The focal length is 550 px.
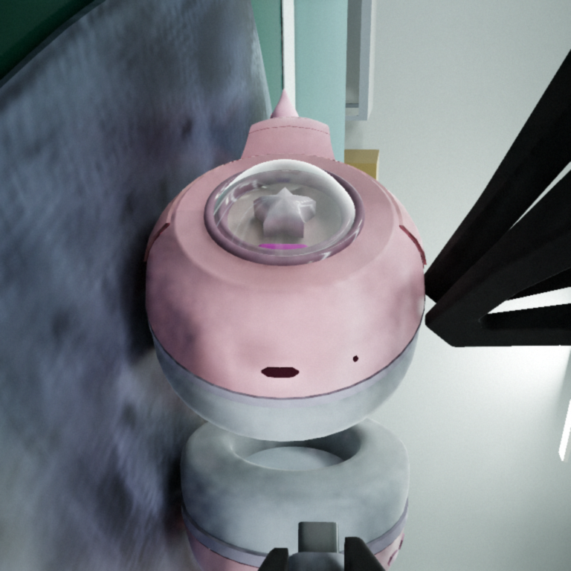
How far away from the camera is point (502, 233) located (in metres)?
0.149

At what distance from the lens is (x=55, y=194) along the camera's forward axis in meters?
0.125

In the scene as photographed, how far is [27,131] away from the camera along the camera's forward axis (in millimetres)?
116

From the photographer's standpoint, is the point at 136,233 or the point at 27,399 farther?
the point at 136,233

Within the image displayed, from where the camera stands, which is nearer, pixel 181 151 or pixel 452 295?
pixel 452 295

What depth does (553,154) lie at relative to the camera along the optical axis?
0.131 metres

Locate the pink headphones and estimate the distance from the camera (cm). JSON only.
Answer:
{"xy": [313, 290], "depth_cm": 13.4}

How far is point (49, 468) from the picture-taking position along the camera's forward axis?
126mm

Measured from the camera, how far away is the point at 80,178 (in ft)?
0.442

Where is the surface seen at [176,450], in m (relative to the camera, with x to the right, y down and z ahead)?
(-0.041, 0.062, 0.207)

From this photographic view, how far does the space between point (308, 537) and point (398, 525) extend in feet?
0.309

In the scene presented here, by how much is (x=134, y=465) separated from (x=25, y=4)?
0.128 m

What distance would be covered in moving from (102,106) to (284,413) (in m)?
0.093

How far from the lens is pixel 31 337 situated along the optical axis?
11.8 centimetres

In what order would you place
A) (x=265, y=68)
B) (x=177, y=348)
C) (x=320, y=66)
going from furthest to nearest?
(x=320, y=66) > (x=265, y=68) > (x=177, y=348)

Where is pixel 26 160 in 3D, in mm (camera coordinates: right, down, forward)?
(-54, -26, 116)

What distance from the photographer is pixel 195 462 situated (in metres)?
0.196

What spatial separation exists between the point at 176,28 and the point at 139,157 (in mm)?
53
